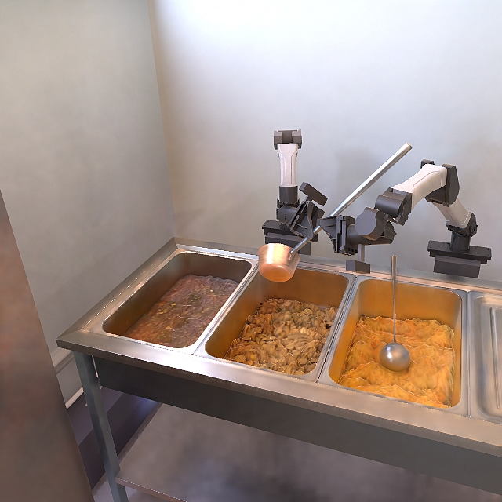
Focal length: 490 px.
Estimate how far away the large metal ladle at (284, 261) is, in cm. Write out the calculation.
Actual size ≈ 10.4 cm
Edges: (282, 244), (288, 279)
Size in the image = √((288 - 282)² + (279 - 244)²) = 36 px
Distance = focal length · actual size / size in the image = 490 · 10.4 / 36 = 141.6 cm
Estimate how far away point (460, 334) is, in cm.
129.4
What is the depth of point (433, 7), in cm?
160.2
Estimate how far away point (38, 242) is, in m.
1.600
